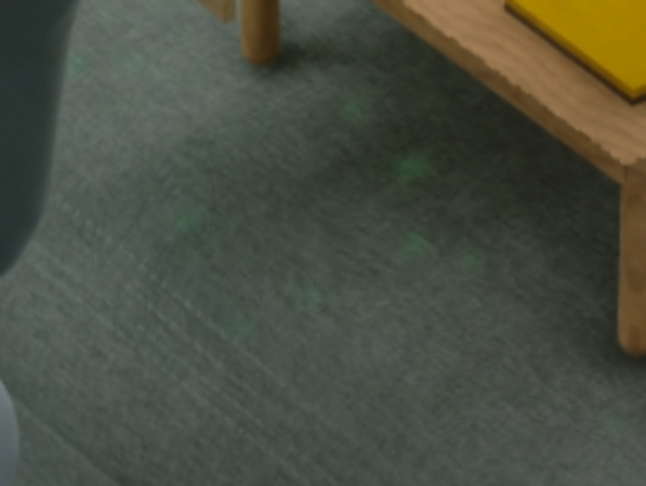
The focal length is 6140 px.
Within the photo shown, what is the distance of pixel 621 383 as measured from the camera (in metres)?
2.003

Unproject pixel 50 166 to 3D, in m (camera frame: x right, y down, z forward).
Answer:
(-0.081, -0.023, 1.820)

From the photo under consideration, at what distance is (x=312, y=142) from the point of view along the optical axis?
2118mm

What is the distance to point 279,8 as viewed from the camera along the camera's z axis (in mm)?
2141

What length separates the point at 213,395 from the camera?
81.53 inches

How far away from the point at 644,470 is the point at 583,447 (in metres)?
0.025

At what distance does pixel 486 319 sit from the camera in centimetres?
203.7

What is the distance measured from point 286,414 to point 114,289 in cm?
9.6

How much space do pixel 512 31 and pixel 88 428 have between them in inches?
8.89

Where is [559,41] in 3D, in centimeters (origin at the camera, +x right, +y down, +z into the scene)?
(7.7, -6.5, 198.8)

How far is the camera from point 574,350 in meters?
2.019

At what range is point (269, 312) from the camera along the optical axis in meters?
2.071

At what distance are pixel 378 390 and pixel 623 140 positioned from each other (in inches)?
5.53

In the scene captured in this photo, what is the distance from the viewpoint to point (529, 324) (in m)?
2.031
